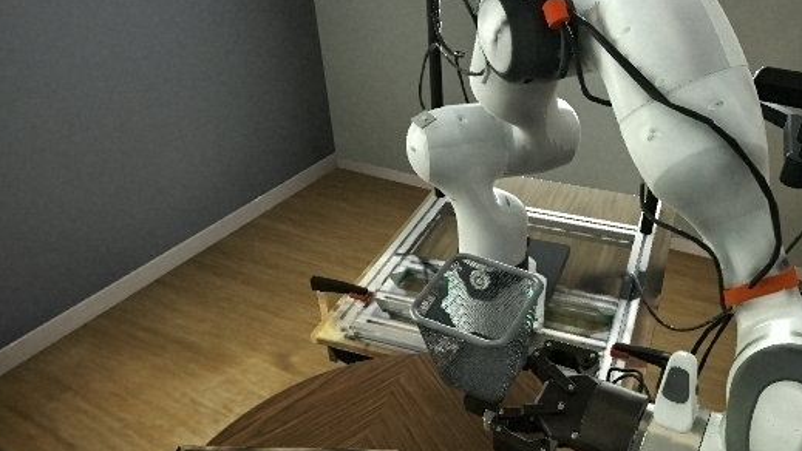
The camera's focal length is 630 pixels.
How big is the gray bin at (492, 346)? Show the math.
Real size: about 13.3 cm
Opposite edges: (451, 387), (491, 261)
Apparent size = sqrt((491 - 451)^2 + (387 - 261)^2) = 132 px
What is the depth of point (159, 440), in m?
2.01
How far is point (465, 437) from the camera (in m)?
0.71
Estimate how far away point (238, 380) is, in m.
2.23
